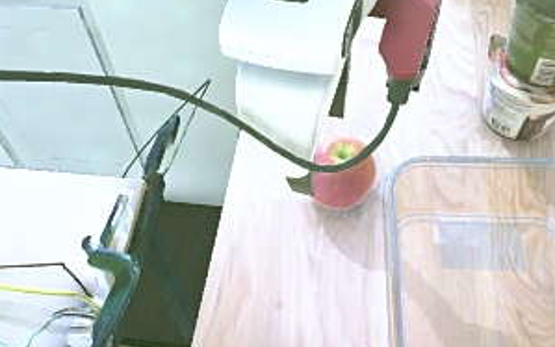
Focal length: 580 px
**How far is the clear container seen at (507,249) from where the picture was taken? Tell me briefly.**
The camera sees the clear container seen at (507,249) at a depth of 53.1 cm.

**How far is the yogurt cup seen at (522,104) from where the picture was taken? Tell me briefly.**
The camera sees the yogurt cup seen at (522,104) at a depth of 55.2 cm.

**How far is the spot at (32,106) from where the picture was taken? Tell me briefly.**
The camera sees the spot at (32,106) at a depth of 136.8 cm.

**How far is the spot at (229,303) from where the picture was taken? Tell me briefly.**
The camera sees the spot at (229,303) at a depth of 51.5 cm.

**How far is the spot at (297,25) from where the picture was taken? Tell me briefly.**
The camera sees the spot at (297,25) at a depth of 28.4 cm.

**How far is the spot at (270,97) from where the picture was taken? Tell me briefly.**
The camera sees the spot at (270,97) at a depth of 31.0 cm.

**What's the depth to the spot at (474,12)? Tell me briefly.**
The spot at (474,12) is at a depth of 71.4 cm.

